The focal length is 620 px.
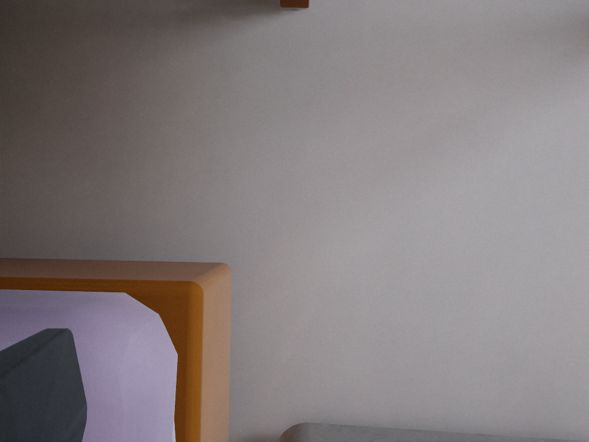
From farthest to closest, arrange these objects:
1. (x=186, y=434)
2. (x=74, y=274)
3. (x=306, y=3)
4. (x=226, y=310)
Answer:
(x=306, y=3)
(x=226, y=310)
(x=74, y=274)
(x=186, y=434)

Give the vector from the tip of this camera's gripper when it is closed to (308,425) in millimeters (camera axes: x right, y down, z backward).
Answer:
(13, 273, -810)

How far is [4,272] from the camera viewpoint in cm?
69.9

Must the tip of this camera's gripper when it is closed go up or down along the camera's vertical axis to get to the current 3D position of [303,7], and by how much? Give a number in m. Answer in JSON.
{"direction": "up", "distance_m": 0.340}

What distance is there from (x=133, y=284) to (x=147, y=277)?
0.032 metres

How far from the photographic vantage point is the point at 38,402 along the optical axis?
0.213 feet

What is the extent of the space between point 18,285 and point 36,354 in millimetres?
635

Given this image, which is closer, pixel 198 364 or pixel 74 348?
pixel 74 348

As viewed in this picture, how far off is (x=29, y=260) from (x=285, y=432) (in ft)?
1.434

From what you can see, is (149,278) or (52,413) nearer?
(52,413)

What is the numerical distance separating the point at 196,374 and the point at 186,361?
19 millimetres

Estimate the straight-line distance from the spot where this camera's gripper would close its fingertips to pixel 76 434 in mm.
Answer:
34

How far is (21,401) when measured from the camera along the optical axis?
2.39 inches

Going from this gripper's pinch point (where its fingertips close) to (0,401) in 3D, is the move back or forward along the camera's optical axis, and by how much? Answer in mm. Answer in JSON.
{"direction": "back", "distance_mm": 21}

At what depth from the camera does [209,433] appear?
0.721 meters

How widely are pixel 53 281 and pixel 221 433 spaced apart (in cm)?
33.1

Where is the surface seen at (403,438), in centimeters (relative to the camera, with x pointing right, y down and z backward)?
(15.0, 29.9, -85.8)

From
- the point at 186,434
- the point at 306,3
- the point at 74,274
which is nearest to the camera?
the point at 186,434

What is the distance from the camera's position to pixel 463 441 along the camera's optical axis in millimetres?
860

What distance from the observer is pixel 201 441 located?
0.654 m

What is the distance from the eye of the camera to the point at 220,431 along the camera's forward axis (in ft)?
2.726

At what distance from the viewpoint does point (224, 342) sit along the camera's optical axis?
848mm

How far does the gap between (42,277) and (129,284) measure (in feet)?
0.313

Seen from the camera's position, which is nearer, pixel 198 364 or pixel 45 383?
pixel 45 383

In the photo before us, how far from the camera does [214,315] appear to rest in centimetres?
74.4

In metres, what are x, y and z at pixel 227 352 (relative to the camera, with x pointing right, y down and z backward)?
(-0.096, 0.189, -0.895)

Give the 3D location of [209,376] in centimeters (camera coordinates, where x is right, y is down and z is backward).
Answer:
(-9.7, 17.6, -71.0)
